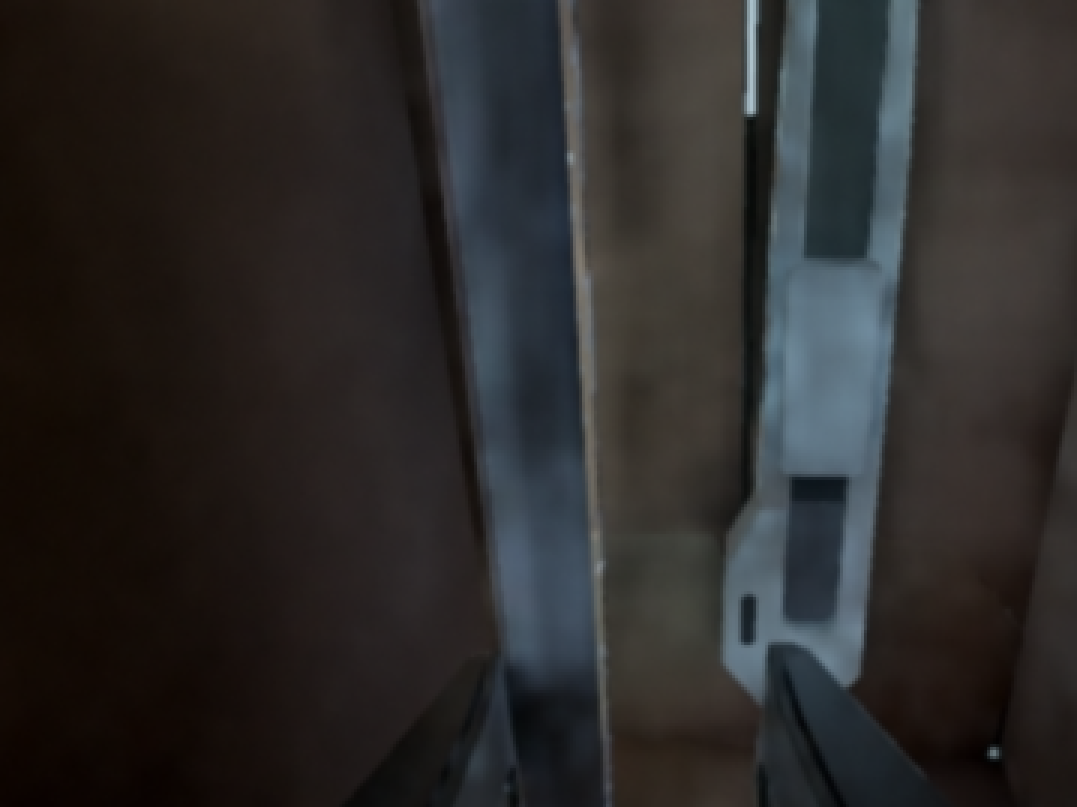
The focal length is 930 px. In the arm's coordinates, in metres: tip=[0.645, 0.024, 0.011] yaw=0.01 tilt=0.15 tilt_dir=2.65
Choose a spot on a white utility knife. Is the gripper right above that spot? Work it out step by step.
White utility knife: pixel (826, 460)
Where the gripper would land: (677, 418)
Error right in the image ≈ 0.024 m
Error up in the image ≈ 0.001 m
Image right, in the arm's axes = (cos(yaw), sin(yaw)) = (cos(0.01), sin(0.01)) = (1.000, 0.010)
Image up, in the arm's axes = (-sin(yaw), cos(yaw)) = (-0.010, 1.000)
Move = error right · image right + error up · image up = 0.024 · (1.000, 0.010) + 0.001 · (-0.010, 1.000) = (0.024, 0.001) m
New position = tip + move = (0.645, 0.024) + (0.024, 0.001) = (0.669, 0.025) m
Length of the move = √(0.024² + 0.001²) = 0.024 m
Lined up (within 0.02 m)? 0.024 ≥ 0.02, so no
